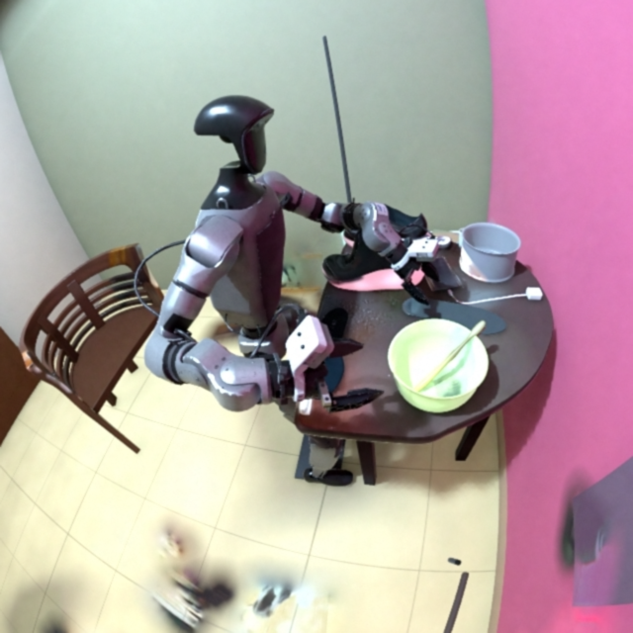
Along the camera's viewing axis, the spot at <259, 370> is 14.9 inches out.
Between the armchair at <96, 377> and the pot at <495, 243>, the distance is 68.5 inches.
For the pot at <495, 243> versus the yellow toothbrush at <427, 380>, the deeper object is the pot.
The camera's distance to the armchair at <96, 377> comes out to 50.4 inches.
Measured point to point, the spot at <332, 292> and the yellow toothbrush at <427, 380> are 15.2 inches apart.
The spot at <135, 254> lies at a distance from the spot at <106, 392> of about 26.3 inches.
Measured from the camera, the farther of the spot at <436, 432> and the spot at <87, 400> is the spot at <87, 400>.
